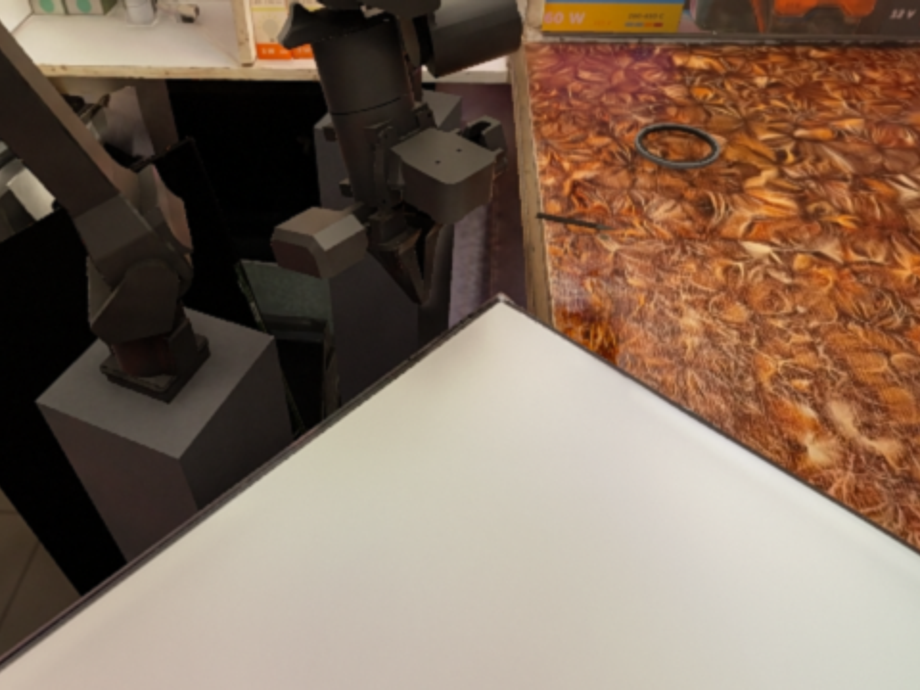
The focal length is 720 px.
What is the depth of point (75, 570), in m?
1.187
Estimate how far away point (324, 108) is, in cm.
132.8
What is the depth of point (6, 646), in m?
1.564
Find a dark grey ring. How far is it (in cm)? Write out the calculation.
Position in the image: (667, 127)
Edge pixels: (634, 145), (720, 145)
Size in the image = 720 - 634 = 86 px
Real size ≈ 9.3 cm
Depth = focal length × real size / size in the image = 720 × 9.3 / 86 = 77.9 cm
